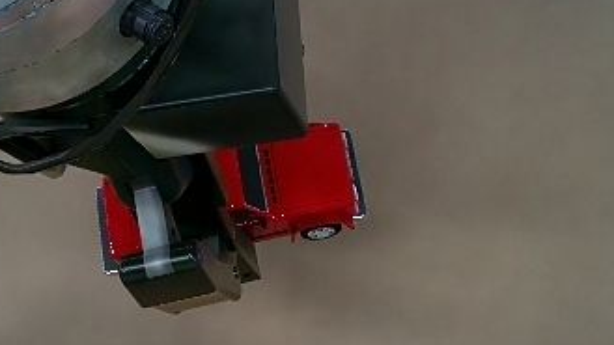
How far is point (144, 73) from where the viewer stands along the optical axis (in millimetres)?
324

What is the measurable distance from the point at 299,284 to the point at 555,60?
0.163 metres

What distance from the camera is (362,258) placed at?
0.543 meters

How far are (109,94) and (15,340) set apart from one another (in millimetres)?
274

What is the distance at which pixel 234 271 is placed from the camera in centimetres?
41.6

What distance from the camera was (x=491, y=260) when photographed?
53.2 cm

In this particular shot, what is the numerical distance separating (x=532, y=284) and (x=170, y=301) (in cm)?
20.5

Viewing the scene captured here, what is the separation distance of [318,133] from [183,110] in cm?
16.9

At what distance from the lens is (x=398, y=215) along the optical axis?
548 mm

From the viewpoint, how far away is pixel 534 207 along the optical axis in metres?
0.538

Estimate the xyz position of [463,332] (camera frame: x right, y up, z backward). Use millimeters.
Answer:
(71, -72, -522)

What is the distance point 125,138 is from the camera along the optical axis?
0.344 meters

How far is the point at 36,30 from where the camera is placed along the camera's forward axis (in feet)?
0.887

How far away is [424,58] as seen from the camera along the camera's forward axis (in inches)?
22.68

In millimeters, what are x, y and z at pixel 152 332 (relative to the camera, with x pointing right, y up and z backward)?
(-74, -77, -547)

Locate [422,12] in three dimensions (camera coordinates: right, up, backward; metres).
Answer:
(0.058, 0.080, -0.586)
